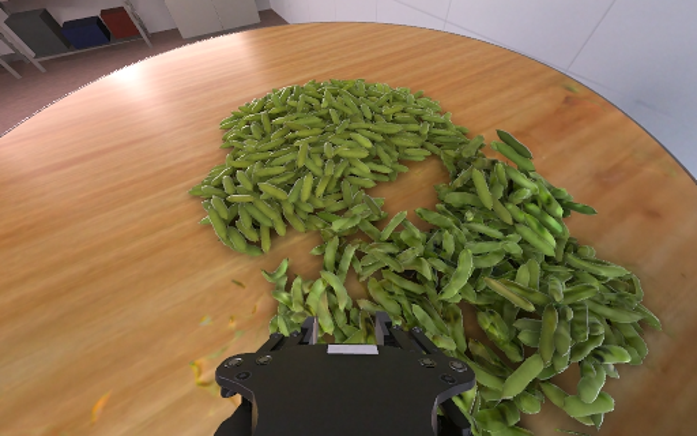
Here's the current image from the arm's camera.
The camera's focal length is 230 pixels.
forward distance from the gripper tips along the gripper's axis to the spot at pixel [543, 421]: 2 inches
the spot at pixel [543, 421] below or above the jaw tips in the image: below
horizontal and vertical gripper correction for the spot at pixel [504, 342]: 6 inches right; 1 inch down
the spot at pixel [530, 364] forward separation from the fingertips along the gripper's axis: 1 inch
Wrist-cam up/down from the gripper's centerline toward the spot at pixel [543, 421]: down
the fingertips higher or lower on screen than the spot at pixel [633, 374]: higher
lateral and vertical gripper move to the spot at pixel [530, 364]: 6 inches right; 2 inches down
